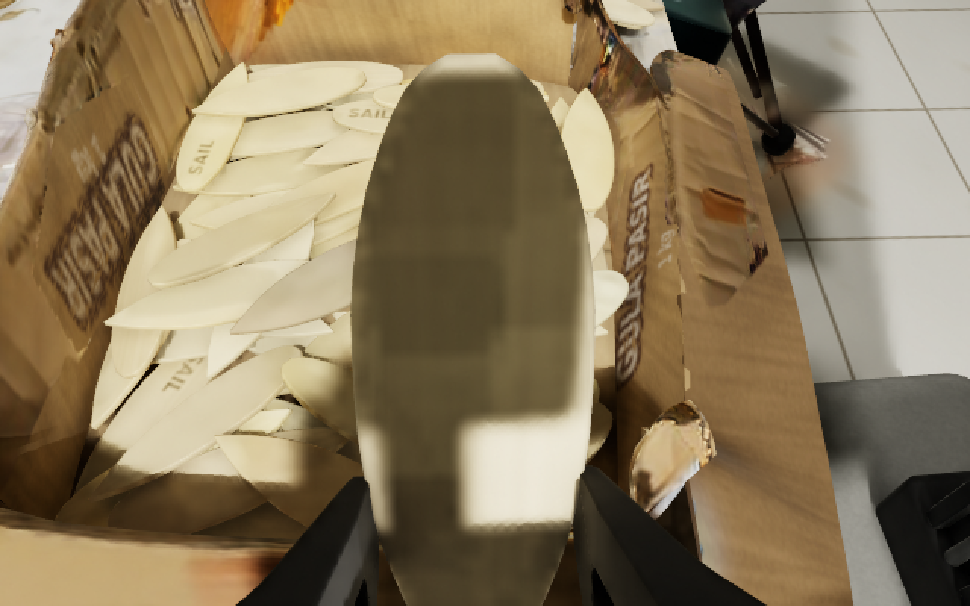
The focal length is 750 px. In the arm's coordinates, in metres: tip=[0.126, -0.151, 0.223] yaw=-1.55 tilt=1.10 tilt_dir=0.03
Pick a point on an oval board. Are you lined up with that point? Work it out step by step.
Oval board: at (203, 140)
Where the gripper would land if lowered straight down: below the image
Error right in the image ≈ -0.154 m
Error up in the image ≈ 0.309 m
Image right, in the arm's axes = (cos(yaw), sin(yaw)) = (cos(-1.55), sin(-1.55)) = (0.021, -1.000)
Image up, in the arm's axes = (-sin(yaw), cos(yaw)) = (1.000, 0.021)
Move = error right × image right + error up × image up = -0.154 × (0.021, -1.000) + 0.309 × (1.000, 0.021) = (0.306, 0.160) m
Goal = tip + move = (0.126, -0.151) + (0.306, 0.160) = (0.432, 0.009) m
Length of the move = √(0.306² + 0.160²) = 0.345 m
Lined up (within 0.02 m)? 0.345 ≥ 0.02, so no
